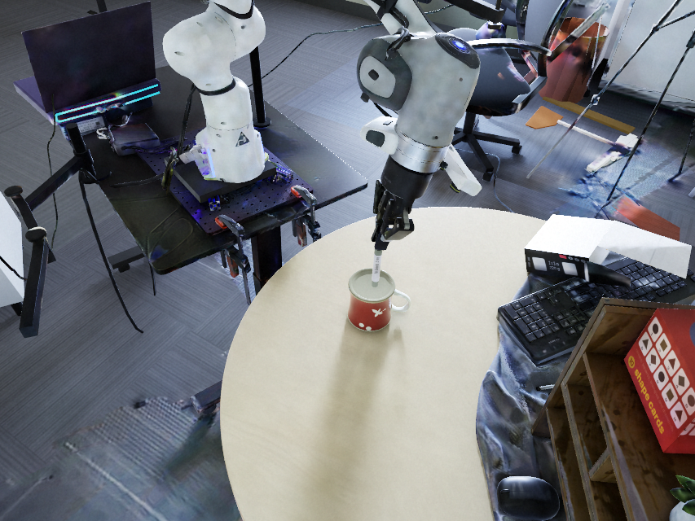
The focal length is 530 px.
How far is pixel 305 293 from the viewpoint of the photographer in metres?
1.15

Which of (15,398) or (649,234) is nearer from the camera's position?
(649,234)

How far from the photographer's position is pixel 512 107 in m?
2.35

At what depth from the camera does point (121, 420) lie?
5.618ft

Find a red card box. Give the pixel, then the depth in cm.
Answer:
(672, 372), 60.8 cm

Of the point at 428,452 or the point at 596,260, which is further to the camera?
the point at 596,260

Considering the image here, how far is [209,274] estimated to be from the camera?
219.2cm

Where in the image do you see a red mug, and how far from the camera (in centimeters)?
(366, 305), 102.8 centimeters

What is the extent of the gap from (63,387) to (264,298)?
107.8 centimetres

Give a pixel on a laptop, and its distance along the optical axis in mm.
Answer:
(118, 60), 1520 mm

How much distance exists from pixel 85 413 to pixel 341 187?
3.726ft

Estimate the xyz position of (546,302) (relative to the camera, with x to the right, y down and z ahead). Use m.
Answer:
(0.416, 0.088, 1.098)

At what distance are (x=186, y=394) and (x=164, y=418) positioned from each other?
0.331ft

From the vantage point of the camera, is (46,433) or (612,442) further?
(46,433)

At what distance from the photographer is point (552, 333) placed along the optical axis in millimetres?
1047

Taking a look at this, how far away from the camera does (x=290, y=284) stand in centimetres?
116.9

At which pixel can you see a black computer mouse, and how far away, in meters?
(521, 505), 0.809 meters

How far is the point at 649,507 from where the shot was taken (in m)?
0.57

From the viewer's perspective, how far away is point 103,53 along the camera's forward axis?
1.47 meters

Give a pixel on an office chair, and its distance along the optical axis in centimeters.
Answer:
(493, 89), 243.3 centimeters

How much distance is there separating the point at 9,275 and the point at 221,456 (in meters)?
1.01

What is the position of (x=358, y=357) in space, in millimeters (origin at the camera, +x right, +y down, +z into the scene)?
(21, 191, 1032)

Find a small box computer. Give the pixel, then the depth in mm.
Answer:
[138,133], 1516 mm
